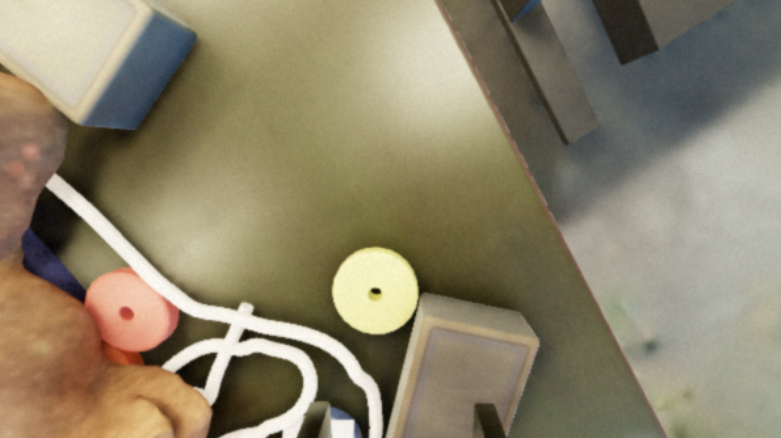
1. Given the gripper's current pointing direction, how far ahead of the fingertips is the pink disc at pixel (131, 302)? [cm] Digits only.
3.9
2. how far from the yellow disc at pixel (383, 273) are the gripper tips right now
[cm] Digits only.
5.8
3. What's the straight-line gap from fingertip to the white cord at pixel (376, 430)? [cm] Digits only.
5.5
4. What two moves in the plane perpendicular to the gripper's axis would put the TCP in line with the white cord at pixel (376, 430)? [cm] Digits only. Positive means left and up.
[+1.3, -3.8]
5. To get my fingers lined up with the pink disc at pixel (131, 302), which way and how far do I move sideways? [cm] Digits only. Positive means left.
+12.1
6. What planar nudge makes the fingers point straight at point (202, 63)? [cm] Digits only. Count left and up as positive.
[+8.0, +12.9]
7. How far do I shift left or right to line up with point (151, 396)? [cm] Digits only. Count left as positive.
+11.0
